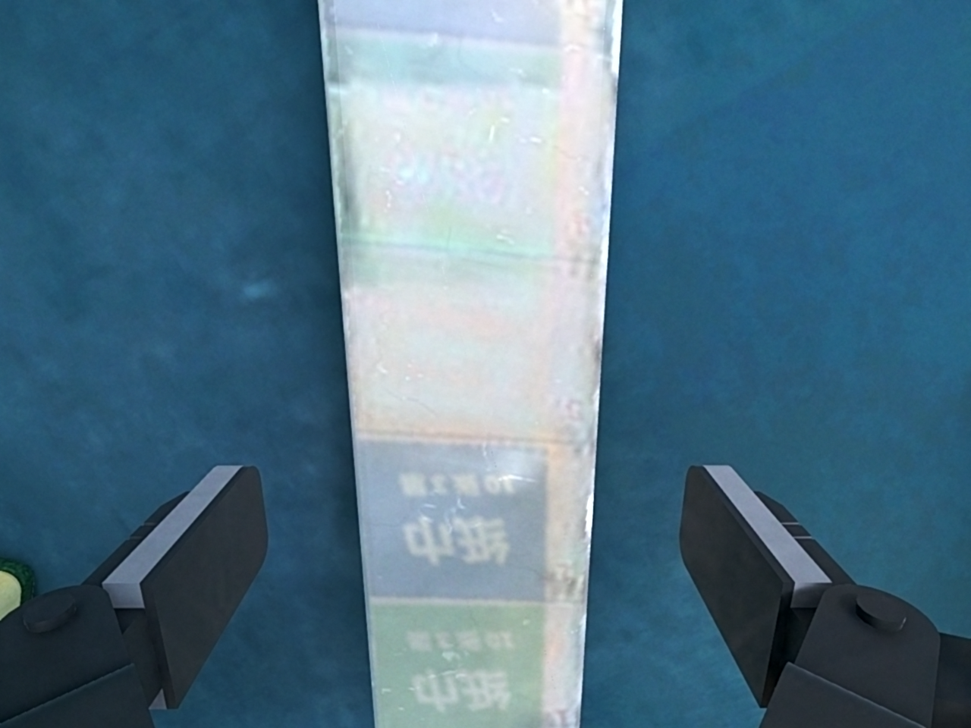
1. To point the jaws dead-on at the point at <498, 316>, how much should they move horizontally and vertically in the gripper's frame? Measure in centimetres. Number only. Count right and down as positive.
(0.6, -2.7)
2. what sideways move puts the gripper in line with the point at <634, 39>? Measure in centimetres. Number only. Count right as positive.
5.0
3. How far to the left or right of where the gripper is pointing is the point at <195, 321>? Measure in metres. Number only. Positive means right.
-0.105
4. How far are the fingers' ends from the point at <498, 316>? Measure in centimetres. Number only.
5.9
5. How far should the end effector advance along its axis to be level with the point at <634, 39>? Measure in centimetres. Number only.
9.7
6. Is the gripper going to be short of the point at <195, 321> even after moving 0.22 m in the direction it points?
no
